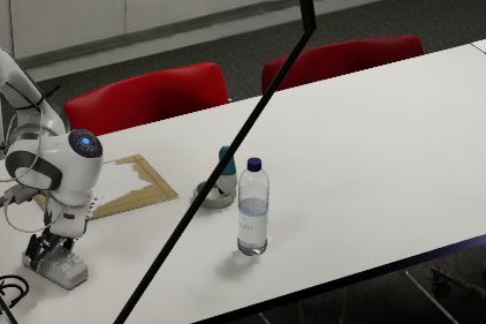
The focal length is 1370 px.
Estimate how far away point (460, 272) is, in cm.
399.6
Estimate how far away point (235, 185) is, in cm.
298.7
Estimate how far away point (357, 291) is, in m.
3.937
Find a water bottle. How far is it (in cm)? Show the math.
Position in the image: (258, 204)
Edge pixels: (238, 211), (268, 212)
Span in the image = sqrt((268 - 238)^2 + (212 - 211)^2) = 30 px
Real span: about 6.0 cm
Depth = focal length * real span / span in the image = 1370 * 6.0 / 30 = 274.0 cm
